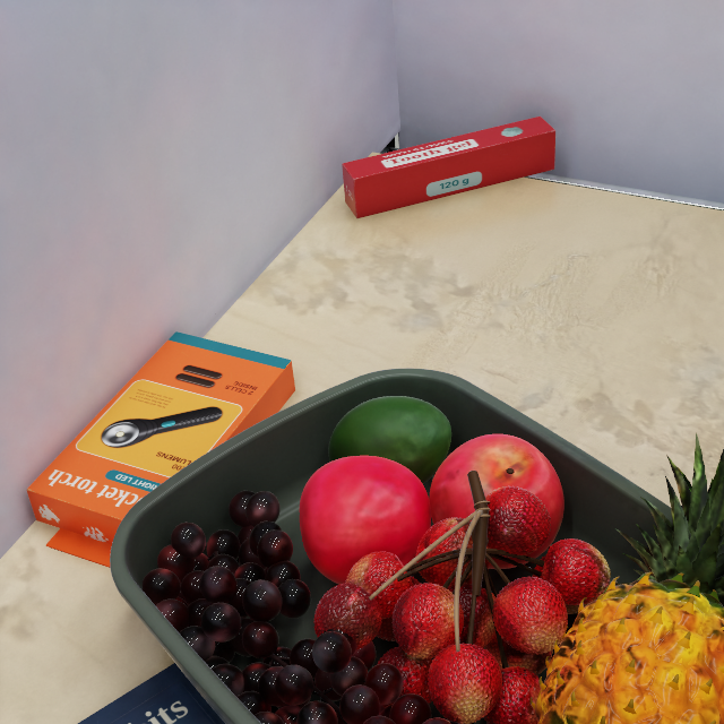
Tell me whether the surface at (558, 204) is closer to the camera than the surface at (134, 181).

Nope

How far back from the lens is the surface at (203, 188), in cm?

91.6 centimetres

Is the camera closer to the surface at (491, 103) than to the surface at (381, 345)?

Nope

Which one's nearer, the surface at (423, 1) or the surface at (342, 625)?

The surface at (342, 625)

Q: distance between the surface at (203, 188) and the surface at (423, 1), in cm?

33.0 centimetres

